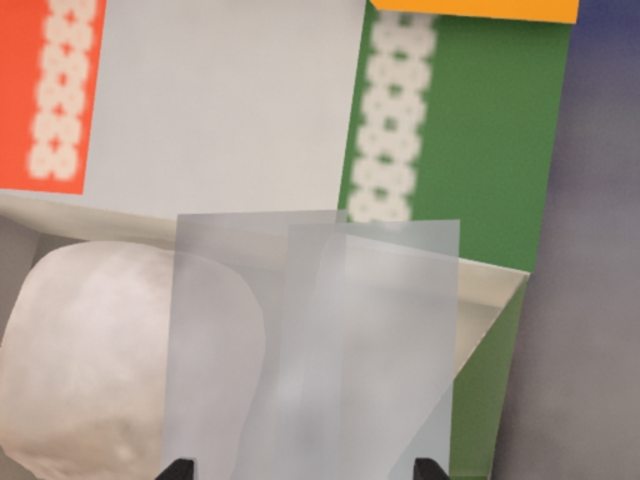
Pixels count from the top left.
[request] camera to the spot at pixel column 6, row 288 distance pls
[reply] 23.9 cm
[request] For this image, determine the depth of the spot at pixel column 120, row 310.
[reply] 19.5 cm
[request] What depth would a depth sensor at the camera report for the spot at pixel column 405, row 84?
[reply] 17.7 cm
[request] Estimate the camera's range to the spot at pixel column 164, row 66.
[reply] 19.2 cm
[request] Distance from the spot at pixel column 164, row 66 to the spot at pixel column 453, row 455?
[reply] 13.1 cm
